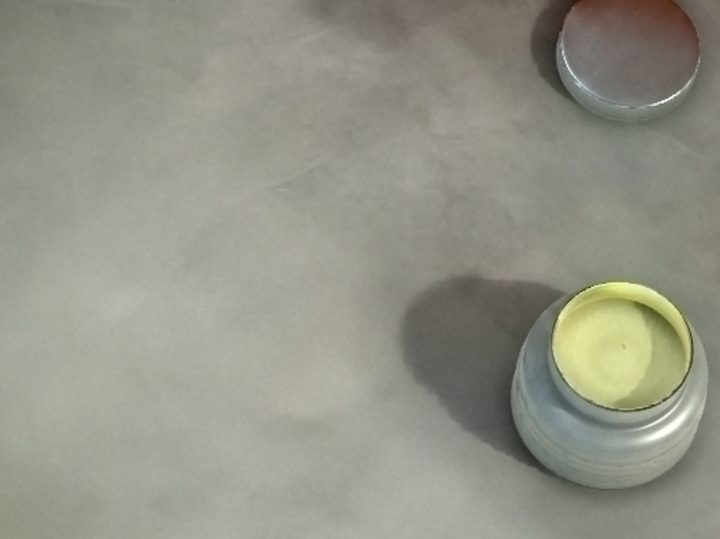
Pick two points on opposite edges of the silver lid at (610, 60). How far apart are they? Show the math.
Actual span ≈ 6.4 cm
Edges: (556, 60), (699, 60)
Span in the image = 699 - 556 = 143 px
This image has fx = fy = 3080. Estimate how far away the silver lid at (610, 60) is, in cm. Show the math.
Depth = focal length * actual span / span in the image = 3080 * 6.4 / 143 = 137.8 cm
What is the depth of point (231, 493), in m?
1.280
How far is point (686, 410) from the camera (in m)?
1.269
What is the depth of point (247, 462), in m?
1.287
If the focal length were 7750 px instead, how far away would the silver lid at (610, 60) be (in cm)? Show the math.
Depth = focal length * actual span / span in the image = 7750 * 6.4 / 143 = 346.9 cm
